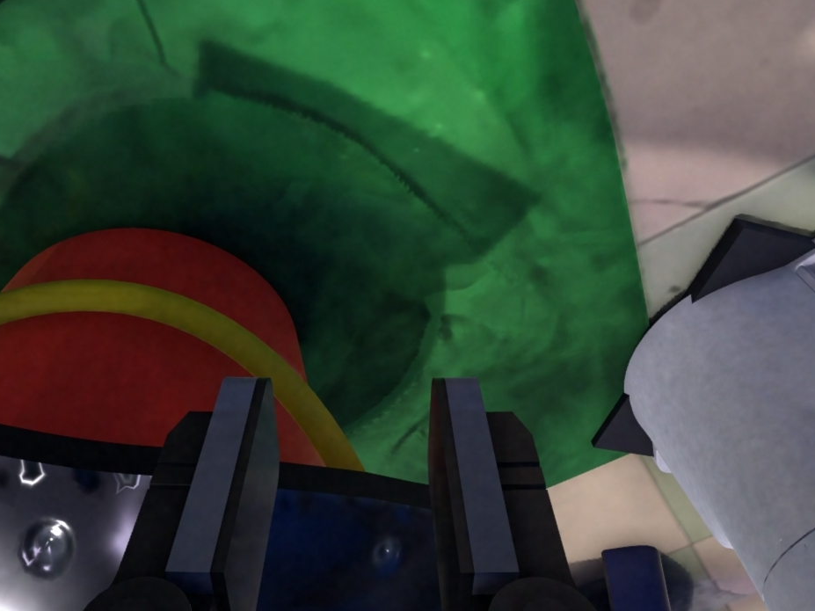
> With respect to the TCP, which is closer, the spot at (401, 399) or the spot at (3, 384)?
The spot at (3, 384)
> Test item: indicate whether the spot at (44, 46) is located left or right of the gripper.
Left
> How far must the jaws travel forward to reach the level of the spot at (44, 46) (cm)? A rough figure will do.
23 cm
